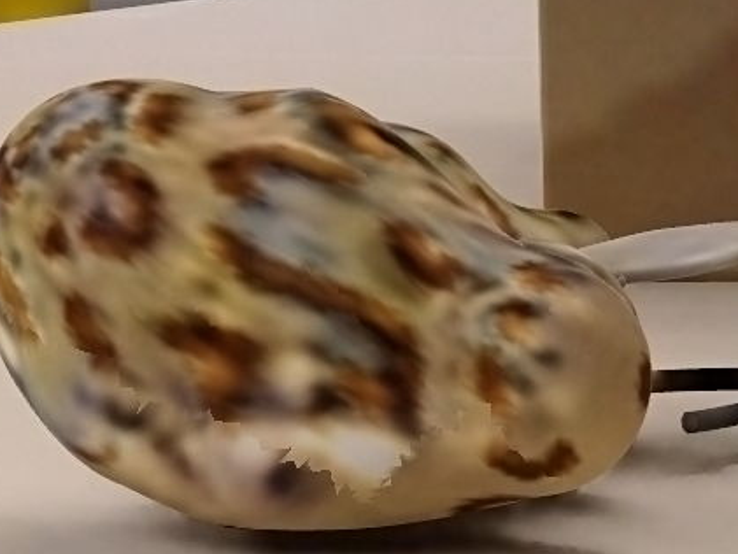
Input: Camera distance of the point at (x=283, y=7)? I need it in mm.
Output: Measured from the camera, the point at (x=283, y=7) is 759 mm away.
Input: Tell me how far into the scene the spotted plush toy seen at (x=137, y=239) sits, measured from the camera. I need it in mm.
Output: Along the camera's viewing axis, the spotted plush toy seen at (x=137, y=239) is 332 mm out.
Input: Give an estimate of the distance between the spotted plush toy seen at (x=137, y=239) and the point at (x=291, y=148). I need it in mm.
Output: Straight-line distance, the spotted plush toy seen at (x=137, y=239) to the point at (x=291, y=148): 14 mm.
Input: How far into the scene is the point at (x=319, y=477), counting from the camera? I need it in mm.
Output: The estimated depth of the point at (x=319, y=477) from the camera is 330 mm.
